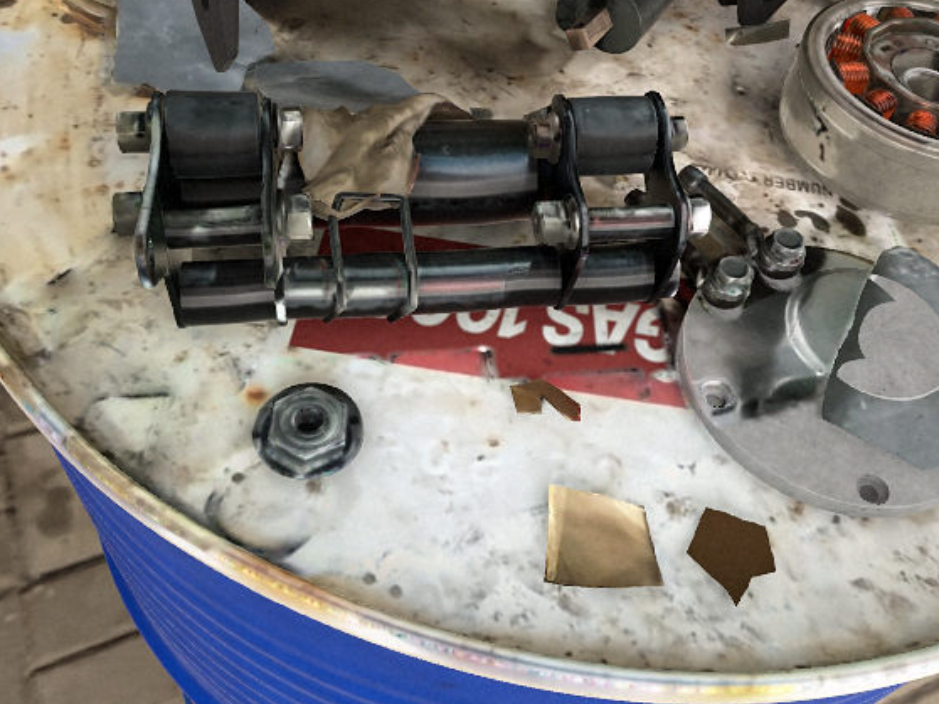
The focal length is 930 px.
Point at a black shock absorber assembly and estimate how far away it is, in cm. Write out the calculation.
Position in the image: (219, 162)
Endpoints: (111, 208), (709, 208)
Apparent size = 709 - 111 = 598 px
Actual size ≈ 19.3 cm
Depth = focal length · actual size / apparent size = 930 · 19.3 / 598 = 30.0 cm
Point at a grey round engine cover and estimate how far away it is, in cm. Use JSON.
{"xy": [776, 362], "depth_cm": 34.3}
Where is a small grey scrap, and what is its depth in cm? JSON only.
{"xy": [759, 32], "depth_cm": 47.5}
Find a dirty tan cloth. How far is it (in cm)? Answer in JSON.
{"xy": [384, 159], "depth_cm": 33.2}
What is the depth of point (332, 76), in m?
0.415
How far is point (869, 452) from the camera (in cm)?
32.4
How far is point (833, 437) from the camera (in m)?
0.326
